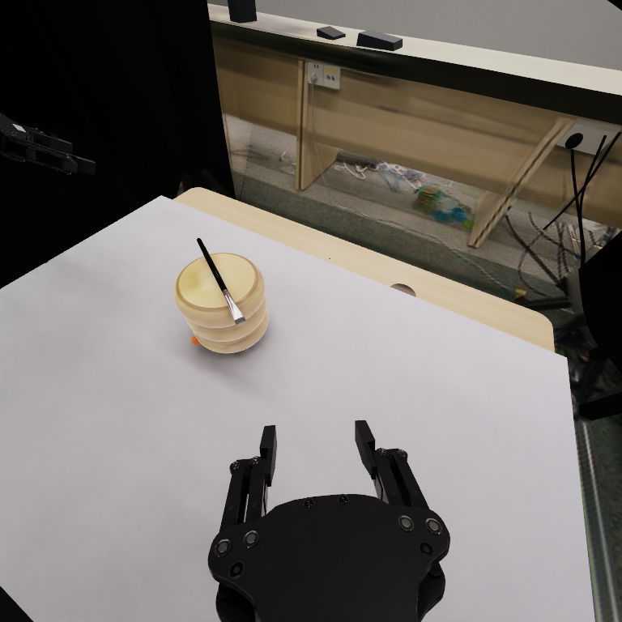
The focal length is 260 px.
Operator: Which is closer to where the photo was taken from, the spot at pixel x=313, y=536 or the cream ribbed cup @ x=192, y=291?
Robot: I'd say the spot at pixel x=313, y=536.
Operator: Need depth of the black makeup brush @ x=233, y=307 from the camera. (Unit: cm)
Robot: Depth: 26.6 centimeters.
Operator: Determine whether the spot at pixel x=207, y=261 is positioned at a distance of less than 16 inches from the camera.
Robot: yes
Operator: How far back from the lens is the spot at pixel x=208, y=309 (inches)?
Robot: It's about 10.6 inches away.
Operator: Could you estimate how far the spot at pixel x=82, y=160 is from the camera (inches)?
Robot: Around 12.8 inches.
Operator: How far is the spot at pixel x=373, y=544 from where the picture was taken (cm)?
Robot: About 9.3 centimeters from the camera.
